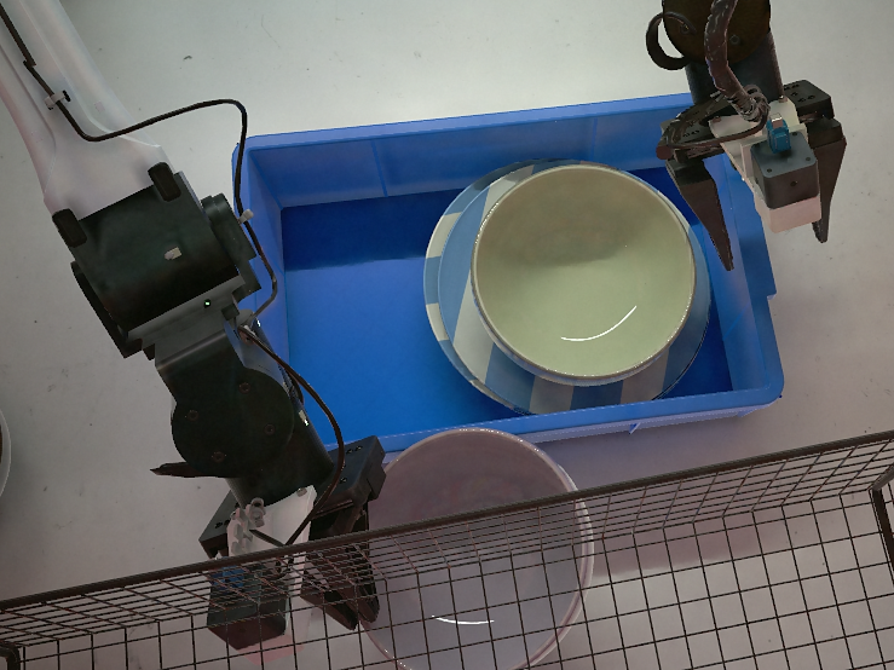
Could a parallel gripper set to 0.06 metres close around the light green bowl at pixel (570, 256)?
No
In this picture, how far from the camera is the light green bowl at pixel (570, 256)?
Approximately 0.838 metres
